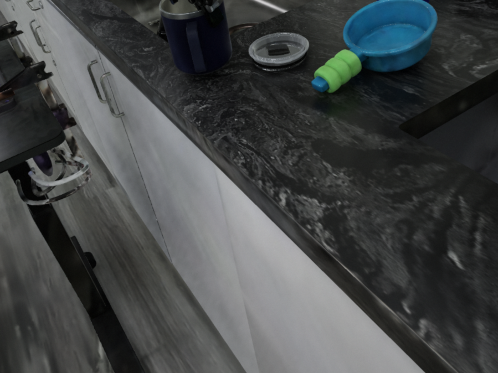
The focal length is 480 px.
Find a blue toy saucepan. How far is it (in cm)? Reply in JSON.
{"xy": [405, 26], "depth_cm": 67.5}
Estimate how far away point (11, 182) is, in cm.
205.2
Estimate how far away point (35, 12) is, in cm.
164.6
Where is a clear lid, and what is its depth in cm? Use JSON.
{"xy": [271, 52], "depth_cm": 72.2}
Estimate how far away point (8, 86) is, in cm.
80.6
